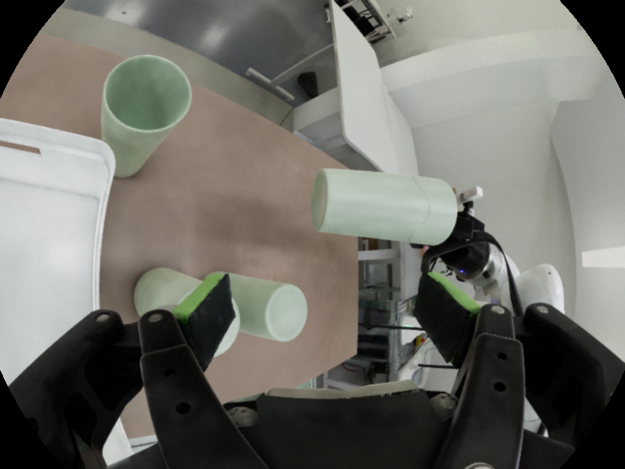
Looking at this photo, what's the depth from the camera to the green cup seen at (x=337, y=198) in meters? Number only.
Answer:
0.213
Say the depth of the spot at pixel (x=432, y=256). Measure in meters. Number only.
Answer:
0.345
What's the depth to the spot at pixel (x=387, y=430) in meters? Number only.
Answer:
0.027
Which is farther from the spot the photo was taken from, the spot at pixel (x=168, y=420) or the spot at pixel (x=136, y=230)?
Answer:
spot at pixel (x=136, y=230)
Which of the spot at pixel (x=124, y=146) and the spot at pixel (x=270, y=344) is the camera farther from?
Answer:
spot at pixel (x=270, y=344)
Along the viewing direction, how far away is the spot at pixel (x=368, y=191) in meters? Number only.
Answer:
0.219
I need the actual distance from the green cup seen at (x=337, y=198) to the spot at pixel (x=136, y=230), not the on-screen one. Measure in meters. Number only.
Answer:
0.269
